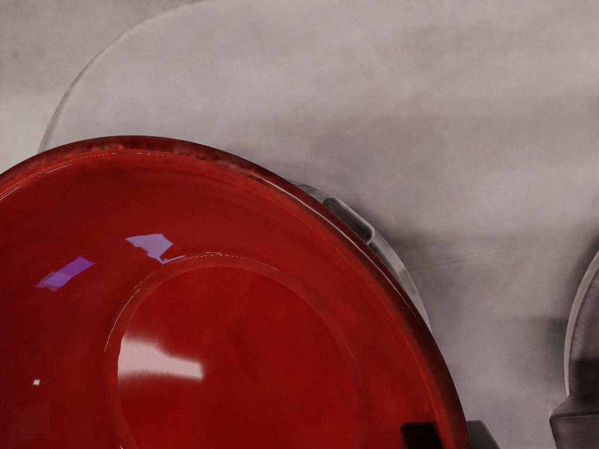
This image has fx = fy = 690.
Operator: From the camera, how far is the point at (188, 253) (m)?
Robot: 0.211 meters
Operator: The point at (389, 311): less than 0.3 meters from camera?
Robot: yes
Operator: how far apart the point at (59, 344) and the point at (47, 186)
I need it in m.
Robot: 0.067 meters
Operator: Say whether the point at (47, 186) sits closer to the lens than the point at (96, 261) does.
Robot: yes
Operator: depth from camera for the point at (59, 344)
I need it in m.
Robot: 0.219 meters
